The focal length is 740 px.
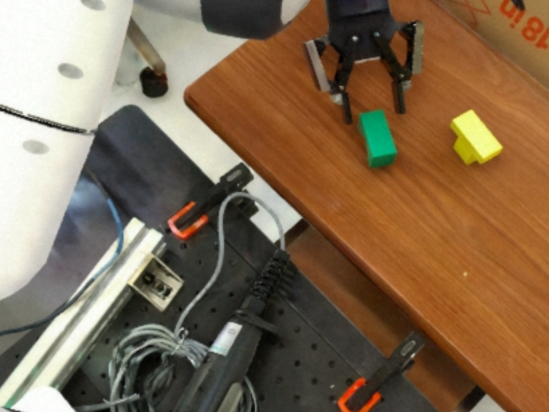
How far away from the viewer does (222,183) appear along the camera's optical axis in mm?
807

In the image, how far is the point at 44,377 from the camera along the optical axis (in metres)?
0.71

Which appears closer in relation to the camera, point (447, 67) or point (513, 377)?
point (513, 377)

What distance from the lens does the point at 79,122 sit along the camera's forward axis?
0.32 m

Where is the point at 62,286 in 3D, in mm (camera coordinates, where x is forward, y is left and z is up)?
(804, 230, -87)

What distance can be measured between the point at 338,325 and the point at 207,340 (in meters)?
0.14

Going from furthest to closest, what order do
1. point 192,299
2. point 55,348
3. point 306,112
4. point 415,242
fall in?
point 306,112
point 415,242
point 192,299
point 55,348

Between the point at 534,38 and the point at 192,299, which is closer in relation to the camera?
the point at 192,299

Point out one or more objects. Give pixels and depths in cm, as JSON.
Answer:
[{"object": "green arch block", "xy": [377, 125], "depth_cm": 88.1}, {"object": "black handheld controller", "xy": [220, 367], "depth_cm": 71.0}, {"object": "yellow block", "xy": [469, 132], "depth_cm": 86.0}]

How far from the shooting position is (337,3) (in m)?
0.83

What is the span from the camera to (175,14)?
0.40m

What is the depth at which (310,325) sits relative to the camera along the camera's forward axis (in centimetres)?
77.6

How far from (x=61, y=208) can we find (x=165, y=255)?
1.546ft

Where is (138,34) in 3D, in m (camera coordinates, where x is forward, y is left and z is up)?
(1.738, 0.316, 0.400)

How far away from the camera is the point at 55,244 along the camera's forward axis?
82.4cm

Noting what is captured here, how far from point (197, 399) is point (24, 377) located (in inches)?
6.70

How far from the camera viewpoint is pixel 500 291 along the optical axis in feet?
2.72

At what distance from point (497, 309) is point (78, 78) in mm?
630
